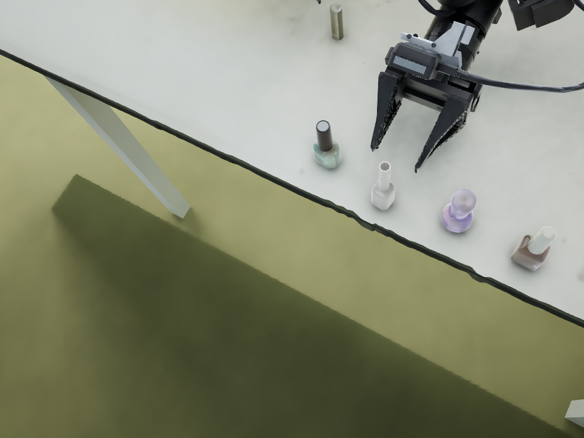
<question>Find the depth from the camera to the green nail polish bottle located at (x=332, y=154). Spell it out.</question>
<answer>Sixty-three centimetres</answer>
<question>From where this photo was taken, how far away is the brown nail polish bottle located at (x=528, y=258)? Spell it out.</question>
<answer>Fifty-six centimetres</answer>
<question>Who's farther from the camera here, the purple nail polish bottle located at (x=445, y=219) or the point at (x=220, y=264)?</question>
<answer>The point at (x=220, y=264)</answer>
